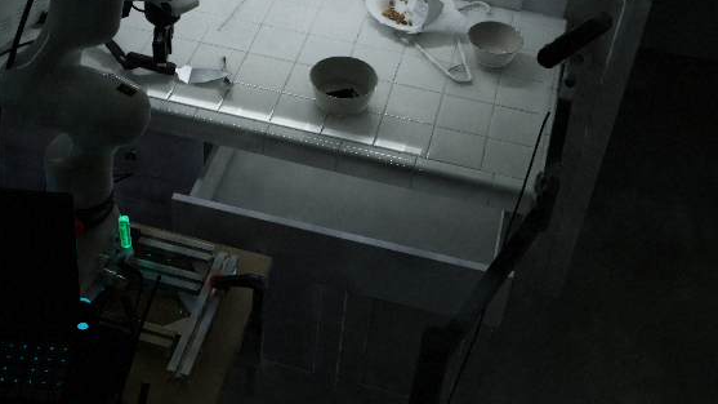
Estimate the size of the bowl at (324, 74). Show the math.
Physical size ≈ 14.5 cm
Edge pixels: (310, 85), (377, 85)
Apparent size = 377 - 310 = 67 px
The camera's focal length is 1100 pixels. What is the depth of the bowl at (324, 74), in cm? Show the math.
Depth = focal length * physical size / apparent size = 1100 * 14.5 / 67 = 238.1 cm
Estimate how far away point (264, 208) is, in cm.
234.5
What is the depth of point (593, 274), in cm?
325.5
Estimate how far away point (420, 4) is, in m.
2.509
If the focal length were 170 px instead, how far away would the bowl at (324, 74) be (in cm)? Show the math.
Depth = focal length * physical size / apparent size = 170 * 14.5 / 67 = 36.8 cm
